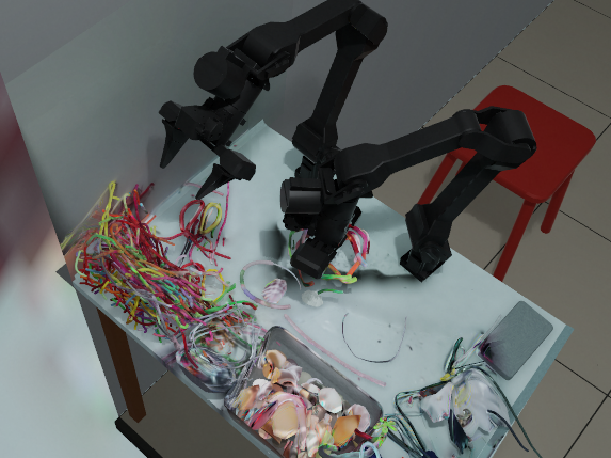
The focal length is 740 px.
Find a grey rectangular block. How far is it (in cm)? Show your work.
Position in the image: (514, 334)
Opposite edges: (498, 325), (531, 355)
Size in the image = √((531 - 498)² + (355 - 325)²) = 45 px
Physical size ≈ 7.9 cm
Distance from the camera = focal length · physical size / size in the image = 740 · 7.9 / 45 = 129.9 cm
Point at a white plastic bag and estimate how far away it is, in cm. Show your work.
Position in the image: (471, 394)
Opposite edges: (455, 414), (496, 393)
Size in the image = √((496 - 455)² + (414 - 393)²) = 46 px
Physical size ≈ 8.4 cm
Distance from the camera = focal length · physical size / size in the image = 740 · 8.4 / 46 = 135.1 cm
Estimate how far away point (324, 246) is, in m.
1.331
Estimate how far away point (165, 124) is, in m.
1.211
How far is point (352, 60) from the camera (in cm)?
132.9
